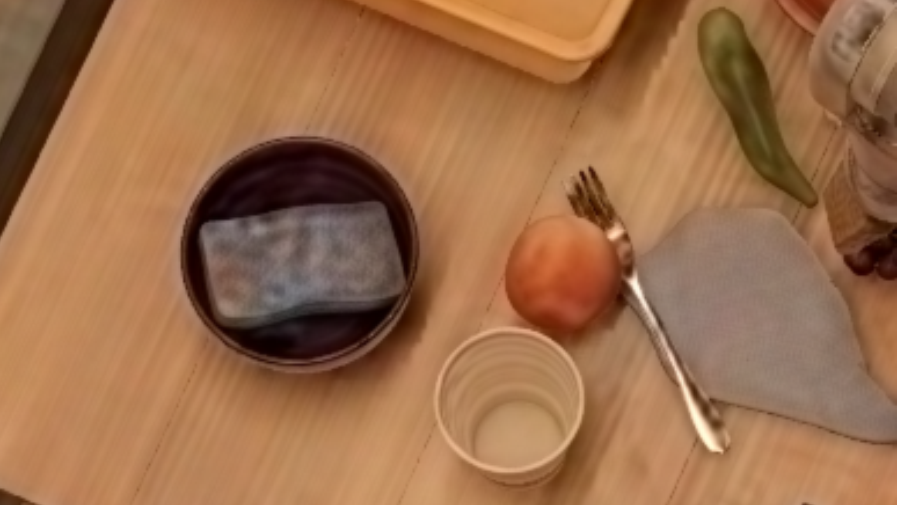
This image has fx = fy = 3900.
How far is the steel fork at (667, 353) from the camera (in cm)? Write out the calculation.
Real size ≈ 18.1 cm
Edges: (586, 193), (718, 453)
Size in pixels = √((718 - 586)² + (453 - 193)²) = 292 px
Distance = focal length × real size / size in pixels = 3900 × 18.1 / 292 = 241.7 cm
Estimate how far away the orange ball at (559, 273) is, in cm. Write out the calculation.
Real size ≈ 6.9 cm
Edges: (505, 273), (621, 273)
Size in pixels = 621 - 505 = 116 px
Distance = focal length × real size / size in pixels = 3900 × 6.9 / 116 = 232.0 cm
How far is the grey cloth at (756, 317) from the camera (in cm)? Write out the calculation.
Real size ≈ 15.8 cm
Edges: (695, 208), (819, 428)
Size in pixels = √((819 - 695)² + (428 - 208)²) = 253 px
Distance = focal length × real size / size in pixels = 3900 × 15.8 / 253 = 243.6 cm
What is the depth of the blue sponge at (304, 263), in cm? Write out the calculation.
Real size ≈ 12.0 cm
Edges: (204, 278), (398, 250)
Size in pixels = √((398 - 204)² + (278 - 250)²) = 196 px
Distance = focal length × real size / size in pixels = 3900 × 12.0 / 196 = 238.8 cm
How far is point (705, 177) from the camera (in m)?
2.396
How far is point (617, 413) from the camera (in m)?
2.369
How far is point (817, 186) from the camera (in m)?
2.388
